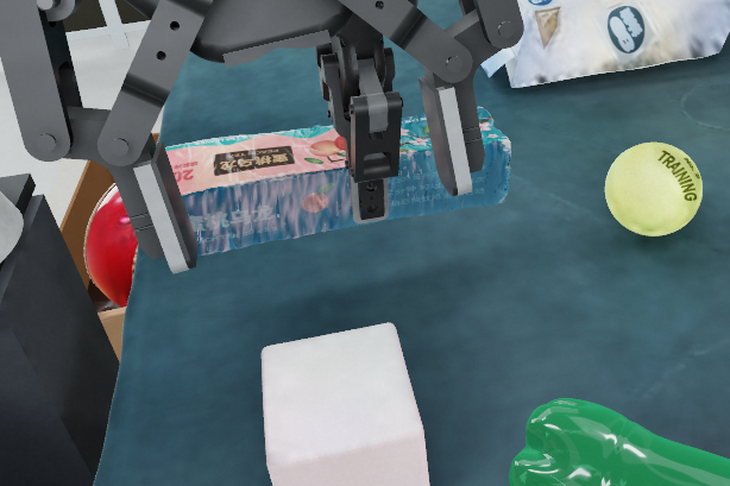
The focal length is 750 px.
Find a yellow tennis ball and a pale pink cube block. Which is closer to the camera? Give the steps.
Yellow tennis ball: pixel (650, 191), depth ≈ 50.4 cm
Pale pink cube block: pixel (370, 460), depth ≈ 34.2 cm
Comparison: 34.2 < 50.4
Closer: pale pink cube block
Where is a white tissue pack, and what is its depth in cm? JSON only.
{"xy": [640, 24], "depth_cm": 71.8}
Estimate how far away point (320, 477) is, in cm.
34.1
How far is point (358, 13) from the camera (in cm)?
21.4
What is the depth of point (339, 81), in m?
0.42
